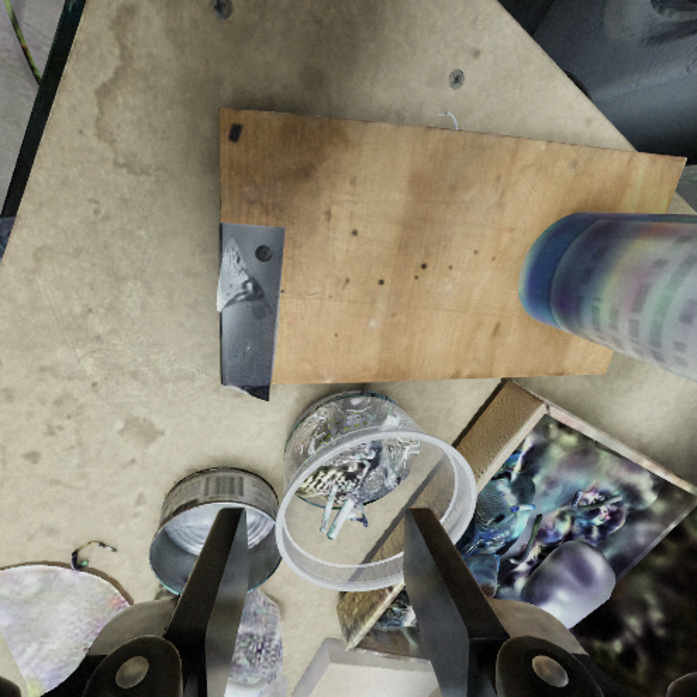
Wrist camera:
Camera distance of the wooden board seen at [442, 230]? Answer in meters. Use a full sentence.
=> Looking through the camera, the wooden board seen at [442, 230] is about 0.201 metres away.
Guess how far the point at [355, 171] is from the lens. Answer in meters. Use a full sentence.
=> Along the camera's viewing axis, the point at [355, 171] is 0.176 metres out.
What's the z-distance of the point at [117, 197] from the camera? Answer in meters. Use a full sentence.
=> The point at [117, 197] has a depth from the camera of 0.168 metres.
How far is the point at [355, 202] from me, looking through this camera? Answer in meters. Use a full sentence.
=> The scene depth at the point at [355, 202] is 0.182 metres.
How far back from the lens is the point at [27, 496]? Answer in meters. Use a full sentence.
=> Seen from the camera, the point at [27, 496] lies at a depth of 0.212 metres.
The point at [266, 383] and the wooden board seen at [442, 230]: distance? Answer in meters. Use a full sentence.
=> The vector from the point at [266, 383] to the wooden board seen at [442, 230] has a length of 0.130 metres.
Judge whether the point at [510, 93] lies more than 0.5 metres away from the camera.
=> No
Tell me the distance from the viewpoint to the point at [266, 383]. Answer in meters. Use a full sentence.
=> The point at [266, 383] appears at a camera distance of 0.209 metres.
